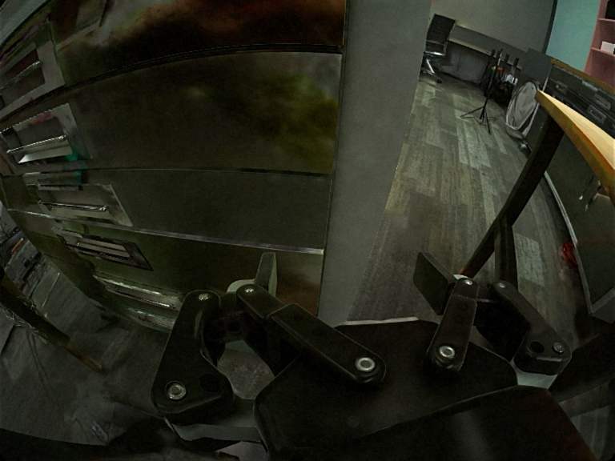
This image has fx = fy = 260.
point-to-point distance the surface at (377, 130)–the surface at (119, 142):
19 centimetres.
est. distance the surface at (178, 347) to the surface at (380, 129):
15 centimetres.
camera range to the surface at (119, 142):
16 centimetres.
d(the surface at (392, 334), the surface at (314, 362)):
3 centimetres.
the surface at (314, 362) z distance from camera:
7 centimetres.
